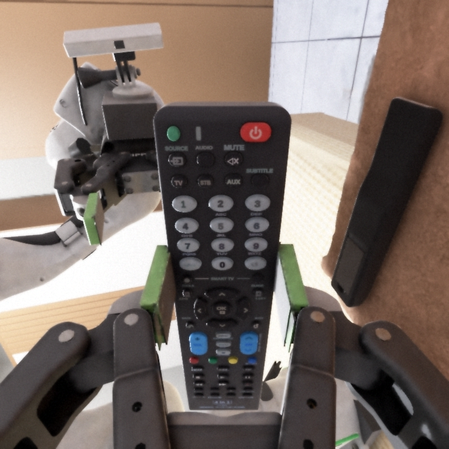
Not the length, the width: how wide is the black tv remote located at (x=369, y=231)?
(a) 2 centimeters
(b) 5 centimeters
(c) 3 centimeters
b
Please tell me the depth of the remote control located at (x=216, y=257) as seen from the camera.
(a) 26 centimeters
(b) 13 centimeters
b
the depth at the black tv remote located at (x=369, y=231)?
(a) 62 centimeters
(b) 15 centimeters
(c) 30 centimeters
c
Check the length of the black tv remote located at (x=369, y=231).
(a) 46 centimeters
(b) 11 centimeters
(c) 22 centimeters
(d) 94 centimeters
c
